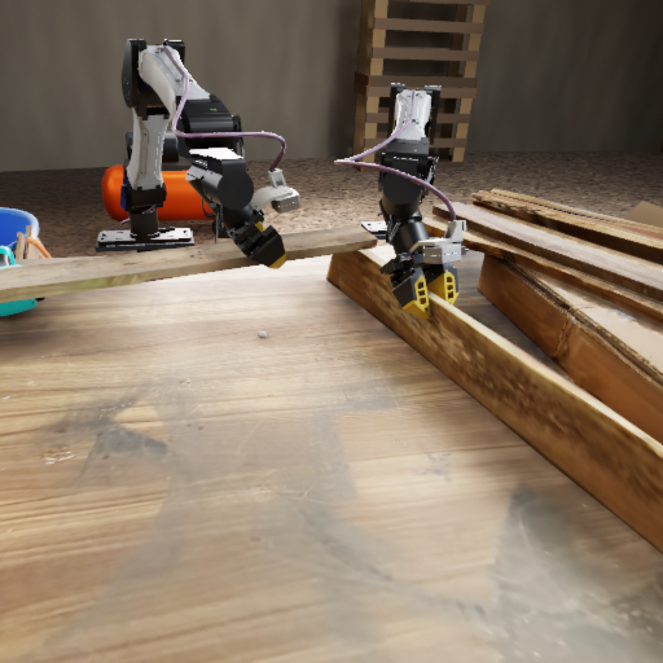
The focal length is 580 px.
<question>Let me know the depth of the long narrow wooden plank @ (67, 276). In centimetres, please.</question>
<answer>85.2 cm.</answer>
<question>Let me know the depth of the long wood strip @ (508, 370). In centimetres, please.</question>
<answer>73.9 cm.</answer>
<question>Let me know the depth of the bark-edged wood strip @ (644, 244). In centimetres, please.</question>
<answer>99.7 cm.</answer>
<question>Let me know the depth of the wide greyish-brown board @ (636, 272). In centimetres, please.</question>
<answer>89.0 cm.</answer>
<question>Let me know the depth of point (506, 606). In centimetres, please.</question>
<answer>52.8 cm.</answer>
